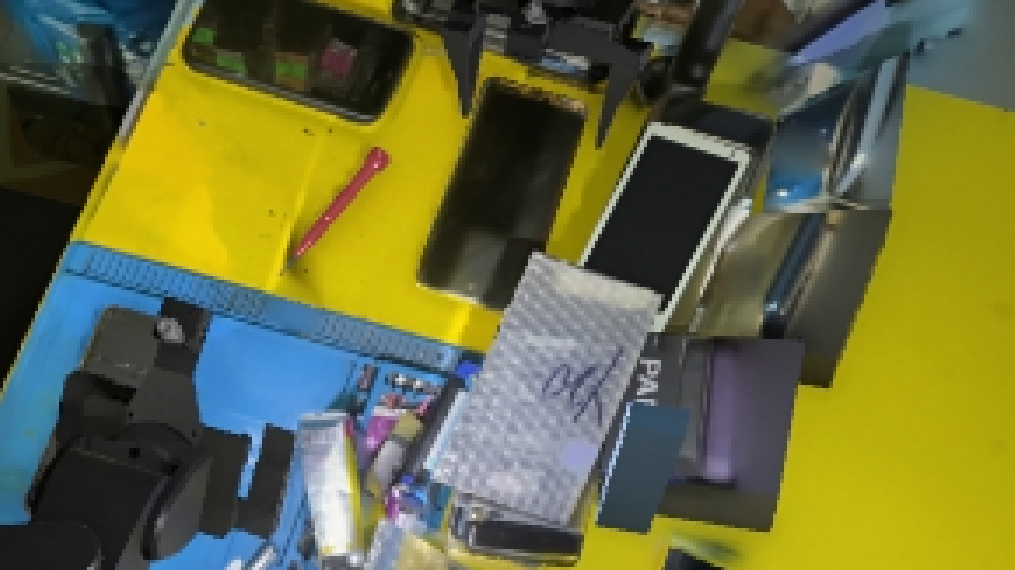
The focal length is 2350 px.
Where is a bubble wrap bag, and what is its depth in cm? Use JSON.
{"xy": [544, 459], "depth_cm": 151.8}
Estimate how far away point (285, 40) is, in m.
1.722
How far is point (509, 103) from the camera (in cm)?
169.2
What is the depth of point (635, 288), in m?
1.564
